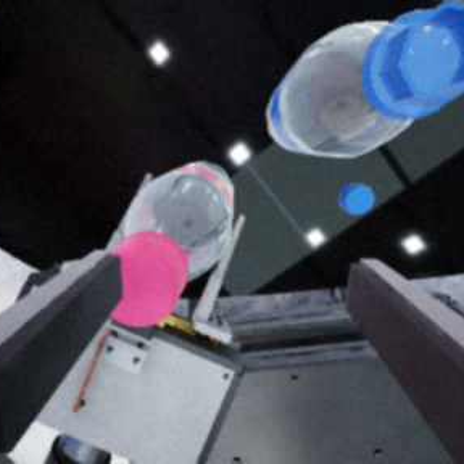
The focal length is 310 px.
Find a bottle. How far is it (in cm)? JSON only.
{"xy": [405, 81], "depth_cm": 8.7}
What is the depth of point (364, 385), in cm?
38.2
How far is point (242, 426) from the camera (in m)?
0.417
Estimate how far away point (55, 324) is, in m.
0.051
